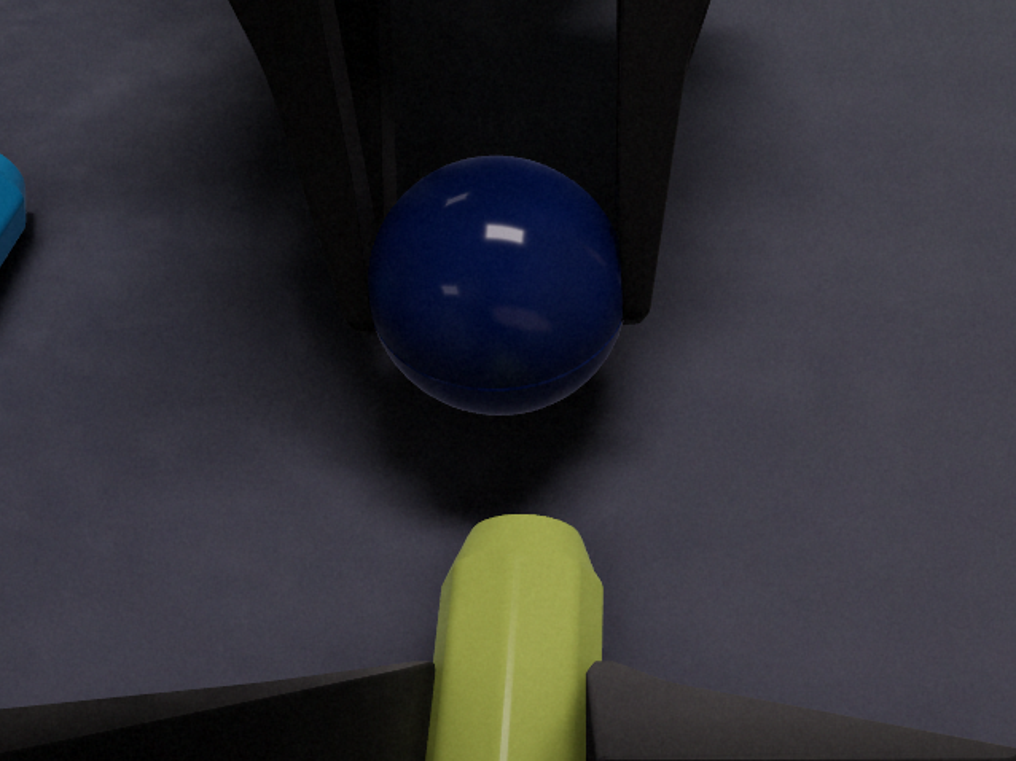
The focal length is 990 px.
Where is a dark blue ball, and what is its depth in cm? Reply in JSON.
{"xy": [521, 301], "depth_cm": 11.7}
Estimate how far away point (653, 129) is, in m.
0.120
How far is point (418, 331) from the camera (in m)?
0.119
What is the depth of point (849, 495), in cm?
15.0
